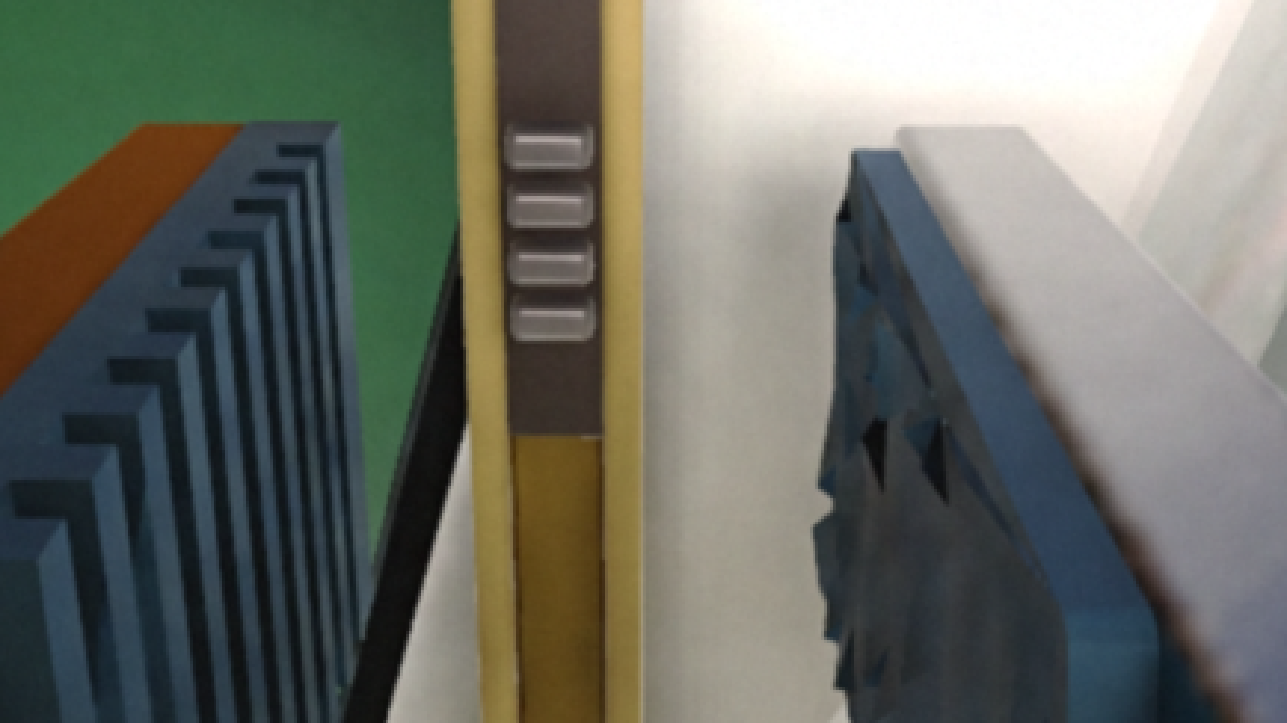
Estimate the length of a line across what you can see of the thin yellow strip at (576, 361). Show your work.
True span ~ 1.0 cm
Edge pixels: (466, 361), (643, 361)
Span in the image = 643 - 466 = 177 px
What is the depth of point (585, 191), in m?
0.094
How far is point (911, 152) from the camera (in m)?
0.070
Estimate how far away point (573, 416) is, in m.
0.101
